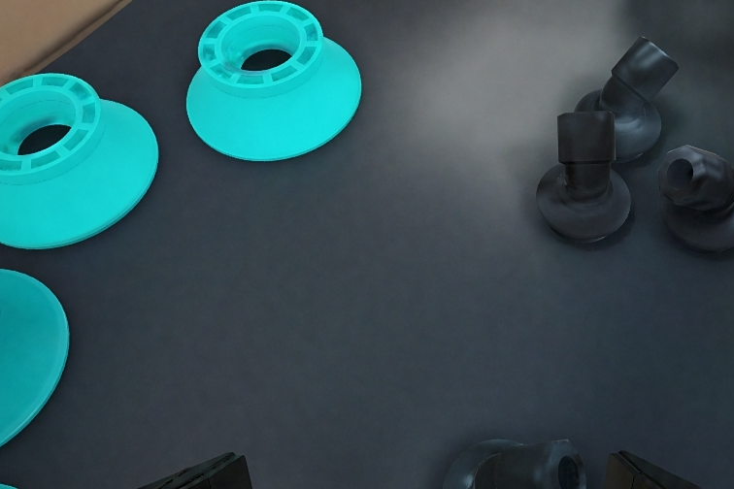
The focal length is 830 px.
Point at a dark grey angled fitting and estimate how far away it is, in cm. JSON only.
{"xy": [723, 220], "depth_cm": 25.1}
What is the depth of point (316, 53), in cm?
27.8
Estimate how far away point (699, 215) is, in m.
0.252
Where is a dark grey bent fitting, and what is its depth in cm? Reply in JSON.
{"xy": [574, 193], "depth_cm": 25.2}
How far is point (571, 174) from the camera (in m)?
0.249
